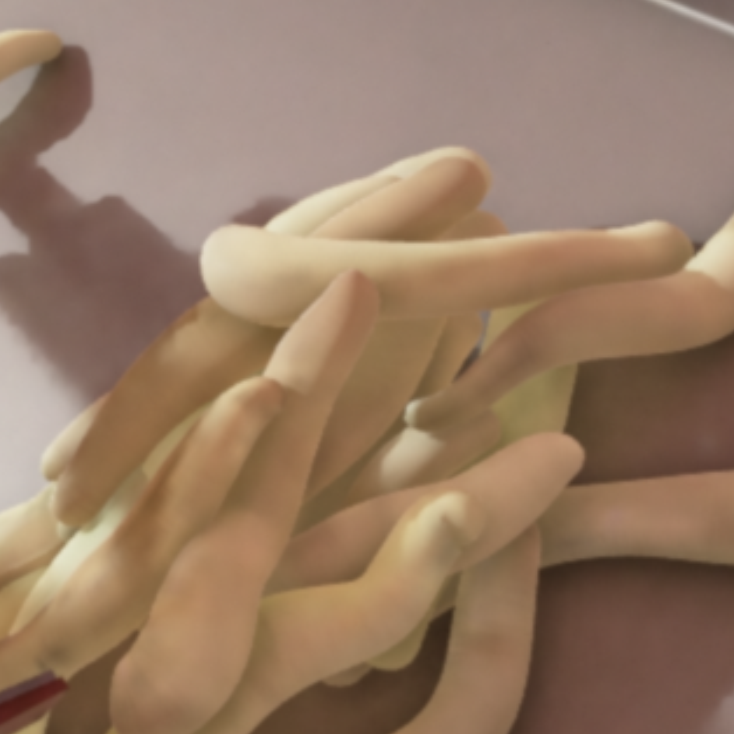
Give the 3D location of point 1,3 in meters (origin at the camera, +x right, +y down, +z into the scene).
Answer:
(-0.161, -0.160, 0.825)

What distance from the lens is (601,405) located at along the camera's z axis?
578mm

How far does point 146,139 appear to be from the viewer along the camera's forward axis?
733 mm

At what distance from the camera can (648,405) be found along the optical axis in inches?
22.50

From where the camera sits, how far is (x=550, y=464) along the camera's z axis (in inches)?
20.72

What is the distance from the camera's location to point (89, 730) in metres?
0.574

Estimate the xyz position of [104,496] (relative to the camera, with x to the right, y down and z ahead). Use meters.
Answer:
(-0.078, 0.038, 0.552)

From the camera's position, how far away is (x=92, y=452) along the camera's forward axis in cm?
55.2

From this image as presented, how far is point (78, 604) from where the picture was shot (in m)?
0.523

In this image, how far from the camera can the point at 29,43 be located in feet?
2.527

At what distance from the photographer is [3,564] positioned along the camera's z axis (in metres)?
0.597

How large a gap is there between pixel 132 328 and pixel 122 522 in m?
0.157

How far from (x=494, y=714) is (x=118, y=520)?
12.3 cm

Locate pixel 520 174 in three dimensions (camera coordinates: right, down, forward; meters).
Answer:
(0.052, -0.066, 0.648)
